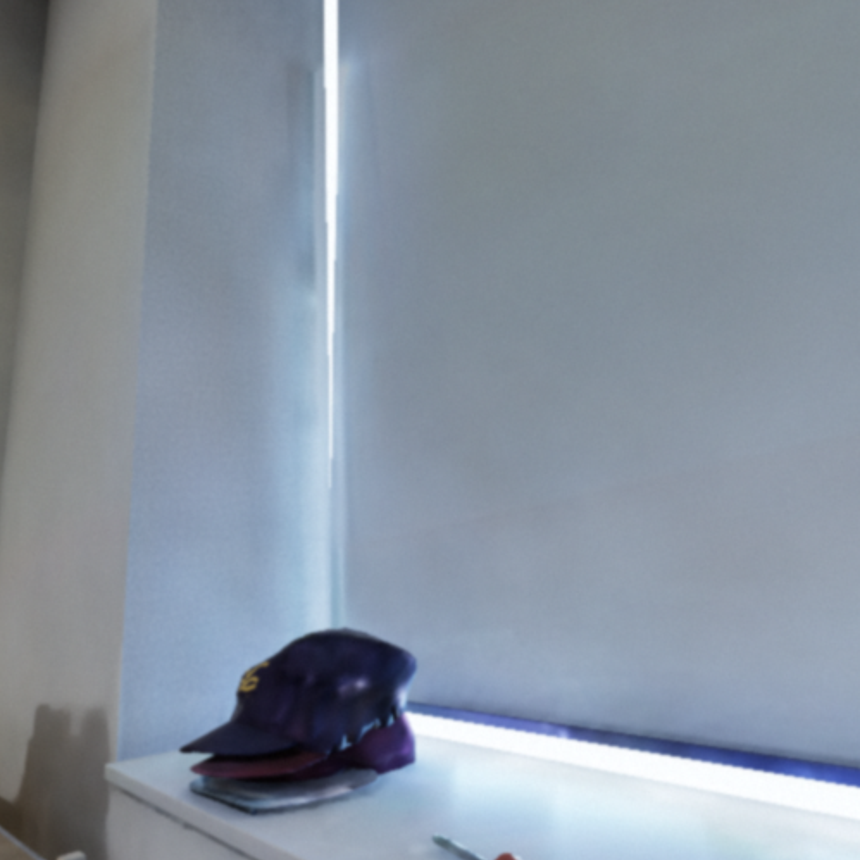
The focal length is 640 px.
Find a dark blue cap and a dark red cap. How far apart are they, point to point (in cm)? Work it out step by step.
Dark blue cap: pixel (340, 707), depth ~ 70.3 cm
Dark red cap: pixel (231, 774), depth ~ 63.3 cm
Difference across the image ~ 10.9 cm
Depth difference = 70.3 - 63.3 = 7.0 cm
Total distance = sqrt(difference across the image**2 + depth difference**2) = sqrt(10.9**2 + 7.0**2) = 13.0 cm
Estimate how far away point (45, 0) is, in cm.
180.4
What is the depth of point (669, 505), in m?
0.700
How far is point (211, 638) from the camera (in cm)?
96.3
